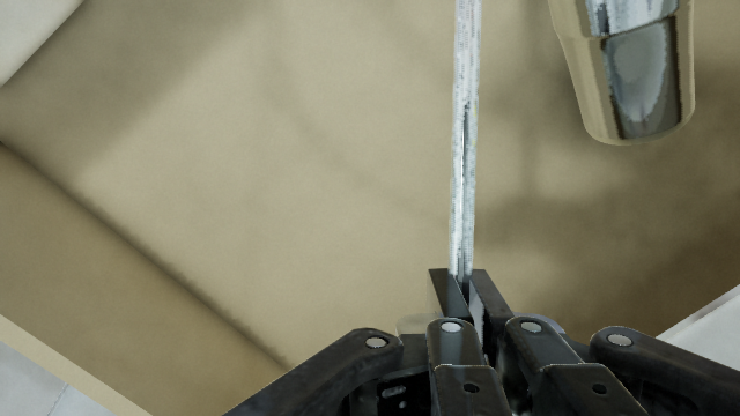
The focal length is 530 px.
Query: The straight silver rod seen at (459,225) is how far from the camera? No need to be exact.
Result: About 6 inches.
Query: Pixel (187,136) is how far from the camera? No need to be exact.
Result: About 13 inches.
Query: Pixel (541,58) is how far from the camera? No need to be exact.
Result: About 13 inches.
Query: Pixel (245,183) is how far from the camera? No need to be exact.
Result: About 13 inches.
